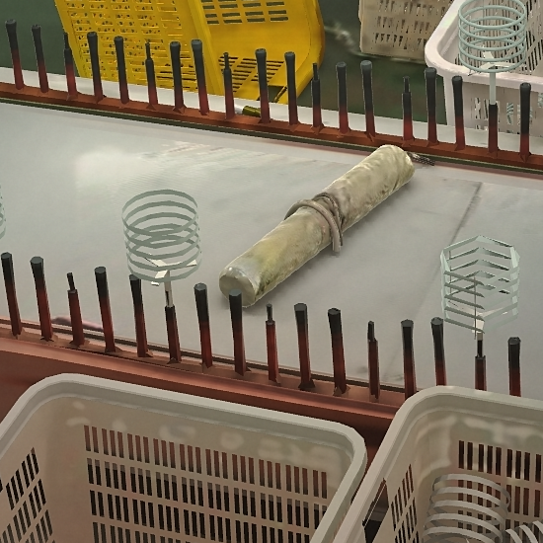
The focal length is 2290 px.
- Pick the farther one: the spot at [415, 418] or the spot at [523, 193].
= spot at [523, 193]
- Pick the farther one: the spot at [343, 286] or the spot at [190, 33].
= spot at [190, 33]
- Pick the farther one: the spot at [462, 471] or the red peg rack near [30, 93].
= red peg rack near [30, 93]
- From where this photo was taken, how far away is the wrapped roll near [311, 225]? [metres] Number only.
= 3.61
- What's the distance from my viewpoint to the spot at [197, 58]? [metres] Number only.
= 3.93
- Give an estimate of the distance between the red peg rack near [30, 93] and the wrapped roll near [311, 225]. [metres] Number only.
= 0.74
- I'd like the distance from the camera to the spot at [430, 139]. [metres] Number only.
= 3.86
